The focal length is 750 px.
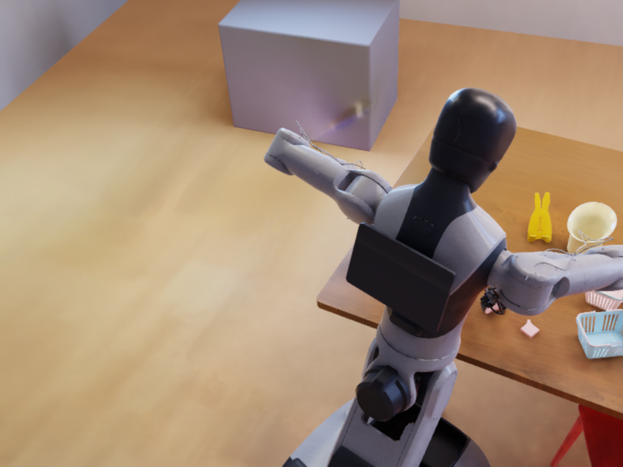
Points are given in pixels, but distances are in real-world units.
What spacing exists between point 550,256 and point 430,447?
0.911m

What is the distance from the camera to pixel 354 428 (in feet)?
7.294

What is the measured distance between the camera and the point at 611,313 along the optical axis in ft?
7.452

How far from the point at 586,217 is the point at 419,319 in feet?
3.406

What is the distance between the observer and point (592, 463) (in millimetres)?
2291

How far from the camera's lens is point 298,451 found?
2512 mm

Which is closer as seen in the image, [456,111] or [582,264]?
[456,111]

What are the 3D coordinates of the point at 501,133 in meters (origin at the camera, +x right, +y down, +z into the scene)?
(0.425, -0.224, 1.685)

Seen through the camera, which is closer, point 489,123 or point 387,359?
point 489,123

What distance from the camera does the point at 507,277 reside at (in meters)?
1.769

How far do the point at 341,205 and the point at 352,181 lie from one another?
0.102 metres

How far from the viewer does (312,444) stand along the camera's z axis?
2.516 m

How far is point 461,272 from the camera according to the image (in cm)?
175.9

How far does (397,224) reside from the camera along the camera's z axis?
182.3 centimetres

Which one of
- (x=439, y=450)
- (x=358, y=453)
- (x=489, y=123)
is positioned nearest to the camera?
(x=489, y=123)

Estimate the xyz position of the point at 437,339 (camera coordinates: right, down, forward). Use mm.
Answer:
(331, 278, 1979)

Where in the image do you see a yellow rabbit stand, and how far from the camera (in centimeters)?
(537,225), 261.9 centimeters

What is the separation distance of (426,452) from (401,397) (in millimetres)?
665

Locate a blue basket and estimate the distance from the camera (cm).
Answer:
[595,351], 226.1 cm
